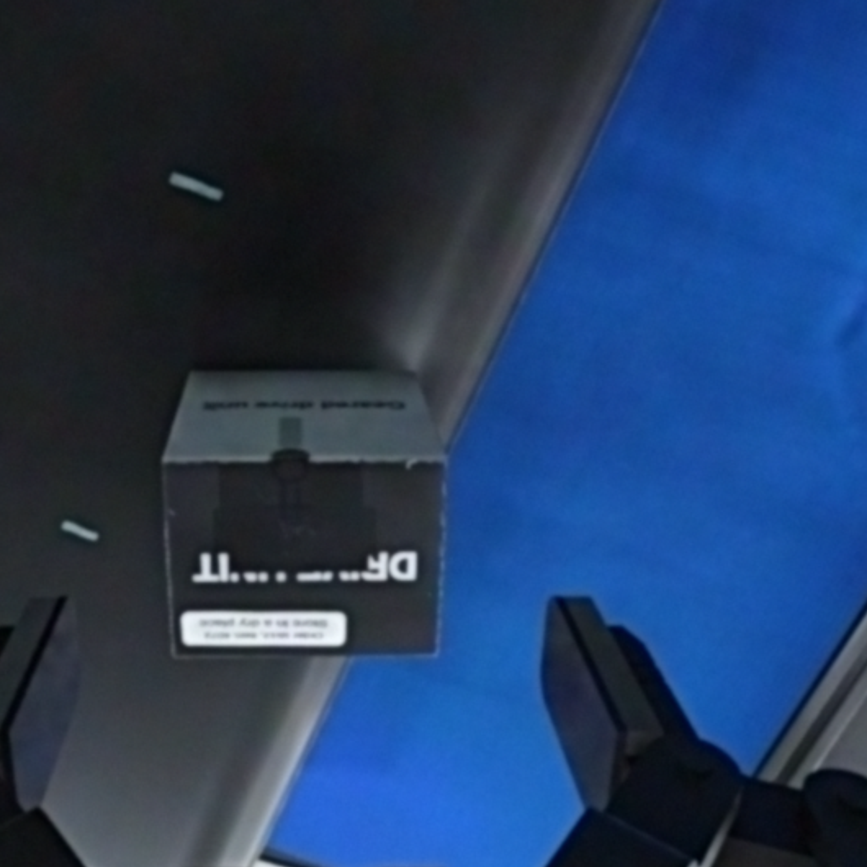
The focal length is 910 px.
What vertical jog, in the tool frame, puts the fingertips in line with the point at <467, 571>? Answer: Down 8.3cm
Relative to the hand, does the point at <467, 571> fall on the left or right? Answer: Right
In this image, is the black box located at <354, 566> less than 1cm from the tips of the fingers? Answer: No
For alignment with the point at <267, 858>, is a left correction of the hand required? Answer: Yes
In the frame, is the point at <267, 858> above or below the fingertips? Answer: Below
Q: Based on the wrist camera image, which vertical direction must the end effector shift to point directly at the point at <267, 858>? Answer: Down
